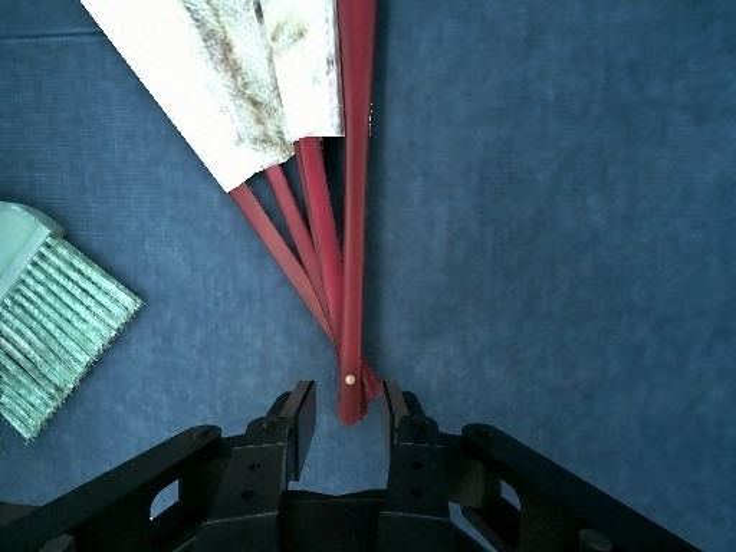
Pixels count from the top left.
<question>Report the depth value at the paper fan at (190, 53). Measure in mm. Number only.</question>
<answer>172</answer>
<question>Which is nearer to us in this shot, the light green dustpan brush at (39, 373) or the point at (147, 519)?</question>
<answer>point at (147, 519)</answer>
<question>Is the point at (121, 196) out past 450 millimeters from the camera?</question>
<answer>Nope</answer>
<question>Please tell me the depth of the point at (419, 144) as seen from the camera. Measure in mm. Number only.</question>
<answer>174</answer>
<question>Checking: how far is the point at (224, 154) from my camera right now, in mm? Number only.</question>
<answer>179</answer>
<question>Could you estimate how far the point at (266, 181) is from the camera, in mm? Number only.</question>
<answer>184</answer>
